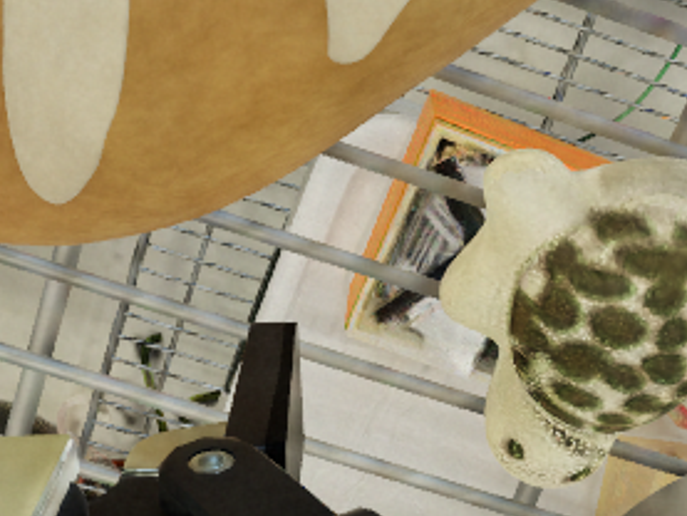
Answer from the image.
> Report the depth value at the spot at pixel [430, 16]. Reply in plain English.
The range from the camera to the spot at pixel [430, 16] is 14.6 cm.
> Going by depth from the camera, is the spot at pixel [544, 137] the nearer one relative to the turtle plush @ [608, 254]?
Nope.
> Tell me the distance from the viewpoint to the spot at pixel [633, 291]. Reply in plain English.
Along the camera's viewing axis, the spot at pixel [633, 291] is 17.0 cm out.
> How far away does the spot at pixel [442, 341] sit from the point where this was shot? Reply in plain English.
The spot at pixel [442, 341] lies at roughly 61.2 cm from the camera.
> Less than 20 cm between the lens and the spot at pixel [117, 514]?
Yep.
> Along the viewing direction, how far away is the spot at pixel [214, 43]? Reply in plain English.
From where the picture was taken, the spot at pixel [214, 43] is about 14.0 cm away.
